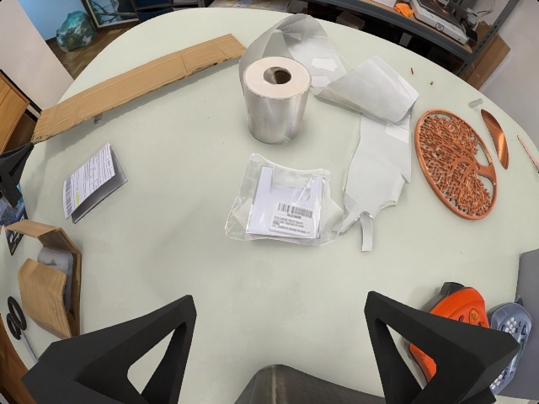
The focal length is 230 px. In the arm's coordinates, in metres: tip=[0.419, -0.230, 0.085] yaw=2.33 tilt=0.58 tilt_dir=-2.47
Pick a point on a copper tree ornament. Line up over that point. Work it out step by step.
Copper tree ornament: pixel (450, 138)
Spot straight below the gripper: (272, 287)
Offset right in the image ≈ 0.314 m
Offset up in the image ≈ 0.208 m
Image right, in the arm's axes = (cos(yaw), sin(yaw)) = (cos(2.33), sin(2.33)) = (-0.688, 0.725)
Image up, in the arm's axes = (-sin(yaw), cos(yaw)) = (-0.725, -0.688)
Move = offset right × image right + offset up × image up = 0.314 × (-0.688, 0.725) + 0.208 × (-0.725, -0.688) = (-0.367, 0.085) m
Goal = tip + move = (0.419, -0.230) + (-0.367, 0.085) = (0.052, -0.145) m
Distance to move = √((-0.367)² + 0.085²) = 0.377 m
Lined up already (within 0.02 m)? 0.377 ≥ 0.02, so no
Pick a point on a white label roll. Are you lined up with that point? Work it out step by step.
White label roll: pixel (285, 81)
Spot straight below the gripper: (272, 287)
Offset right in the image ≈ 0.017 m
Offset up in the image ≈ 0.221 m
Image right, in the arm's axes = (cos(yaw), sin(yaw)) = (cos(2.33), sin(2.33)) = (-0.688, 0.725)
Image up, in the arm's axes = (-sin(yaw), cos(yaw)) = (-0.725, -0.688)
Move = offset right × image right + offset up × image up = 0.017 × (-0.688, 0.725) + 0.221 × (-0.725, -0.688) = (-0.172, -0.140) m
Goal = tip + move = (0.419, -0.230) + (-0.172, -0.140) = (0.247, -0.370) m
Distance to move = √((-0.172)² + (-0.140)²) = 0.222 m
Lined up (within 0.02 m)? 0.222 ≥ 0.02, so no
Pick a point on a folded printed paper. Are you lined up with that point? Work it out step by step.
Folded printed paper: pixel (98, 176)
Spot straight below the gripper: (272, 287)
Offset right in the image ≈ -0.228 m
Offset up in the image ≈ 0.128 m
Image right, in the arm's axes = (cos(yaw), sin(yaw)) = (cos(2.33), sin(2.33)) = (-0.688, 0.725)
Image up, in the arm's axes = (-sin(yaw), cos(yaw)) = (-0.725, -0.688)
Move = offset right × image right + offset up × image up = -0.228 × (-0.688, 0.725) + 0.128 × (-0.725, -0.688) = (0.064, -0.253) m
Goal = tip + move = (0.419, -0.230) + (0.064, -0.253) = (0.483, -0.483) m
Distance to move = √(0.064² + (-0.253)²) = 0.261 m
Lined up (within 0.02 m)? 0.261 ≥ 0.02, so no
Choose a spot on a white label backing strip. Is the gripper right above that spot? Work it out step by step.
White label backing strip: pixel (386, 154)
Spot straight below the gripper: (272, 287)
Offset right in the image ≈ 0.163 m
Offset up in the image ≈ 0.165 m
Image right, in the arm's axes = (cos(yaw), sin(yaw)) = (cos(2.33), sin(2.33)) = (-0.688, 0.725)
Image up, in the arm's axes = (-sin(yaw), cos(yaw)) = (-0.725, -0.688)
Move = offset right × image right + offset up × image up = 0.163 × (-0.688, 0.725) + 0.165 × (-0.725, -0.688) = (-0.232, 0.005) m
Goal = tip + move = (0.419, -0.230) + (-0.232, 0.005) = (0.187, -0.225) m
Distance to move = √((-0.232)² + 0.005²) = 0.232 m
Lined up (within 0.02 m)? 0.232 ≥ 0.02, so no
